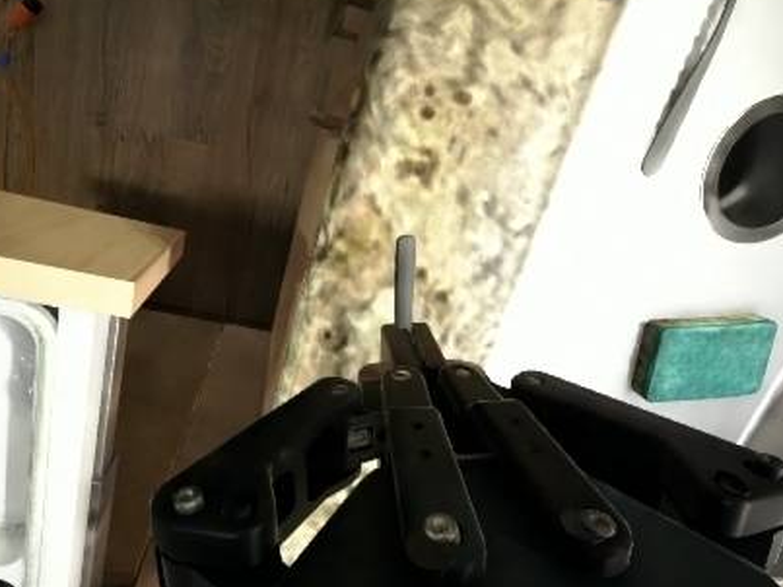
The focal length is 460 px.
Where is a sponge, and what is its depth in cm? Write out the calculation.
Position in the image: (673, 350)
Endpoints: (635, 362), (771, 353)
Apparent size = √((771 − 635)² + (362 − 353)²) = 136 px
True size ≈ 11.2 cm
Depth = focal length × true size ÷ apparent size = 460 × 11.2 ÷ 136 = 37.9 cm
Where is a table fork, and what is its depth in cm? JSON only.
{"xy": [673, 121], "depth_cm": 32.8}
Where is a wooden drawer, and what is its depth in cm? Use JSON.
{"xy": [96, 259], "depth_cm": 23.4}
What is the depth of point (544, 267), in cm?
36.2
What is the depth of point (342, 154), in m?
0.182
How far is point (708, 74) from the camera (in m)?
0.326
